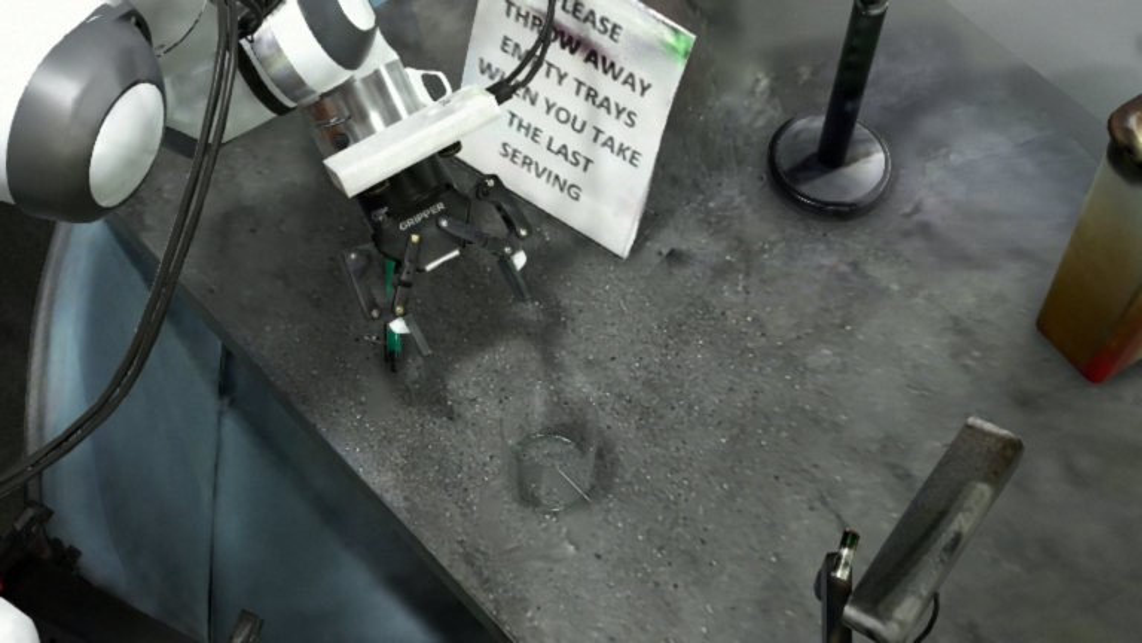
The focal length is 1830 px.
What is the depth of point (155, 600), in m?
1.65
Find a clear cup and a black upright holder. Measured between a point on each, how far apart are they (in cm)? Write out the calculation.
Clear cup: pixel (543, 472), depth: about 146.8 cm
Black upright holder: pixel (805, 167), depth: about 171.1 cm
Difference in the image plane: about 35.7 cm
Depth difference = 171.1 - 146.8 = 24.3 cm
Distance = sqrt(difference in the image plane^2 + depth difference^2) = sqrt(35.7^2 + 24.3^2) = 43.2 cm
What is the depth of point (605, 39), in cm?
154.9
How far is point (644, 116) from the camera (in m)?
1.57
